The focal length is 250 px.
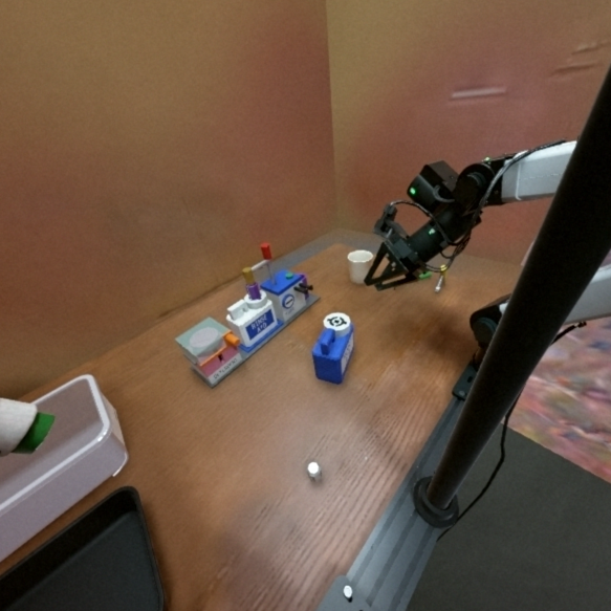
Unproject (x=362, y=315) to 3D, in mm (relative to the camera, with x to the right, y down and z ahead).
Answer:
(153, 29, 672)

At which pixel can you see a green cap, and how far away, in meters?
[39,421], 0.323 meters

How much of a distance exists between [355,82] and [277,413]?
1.03 metres

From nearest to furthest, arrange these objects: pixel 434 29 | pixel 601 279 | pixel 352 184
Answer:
pixel 601 279, pixel 434 29, pixel 352 184

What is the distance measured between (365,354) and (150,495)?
45.8 cm

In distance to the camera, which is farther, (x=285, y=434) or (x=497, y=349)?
(x=285, y=434)

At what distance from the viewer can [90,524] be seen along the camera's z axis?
0.35 meters

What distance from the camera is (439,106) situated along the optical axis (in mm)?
709

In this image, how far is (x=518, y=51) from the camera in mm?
564

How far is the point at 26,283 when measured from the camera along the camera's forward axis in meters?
0.54

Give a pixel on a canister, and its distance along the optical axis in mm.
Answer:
[342,346], 486 mm

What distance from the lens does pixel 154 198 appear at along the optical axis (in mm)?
650

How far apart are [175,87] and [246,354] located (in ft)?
2.15

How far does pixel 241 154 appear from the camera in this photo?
76.5cm

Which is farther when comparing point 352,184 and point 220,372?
point 352,184

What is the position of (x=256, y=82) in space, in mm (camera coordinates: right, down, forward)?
(-140, -635, 722)

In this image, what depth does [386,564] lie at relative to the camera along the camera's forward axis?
291mm

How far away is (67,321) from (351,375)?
2.262 ft

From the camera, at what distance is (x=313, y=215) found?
3.492 ft

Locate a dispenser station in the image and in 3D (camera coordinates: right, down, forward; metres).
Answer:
(280, 287), at (-0.064, -0.045, 0.642)
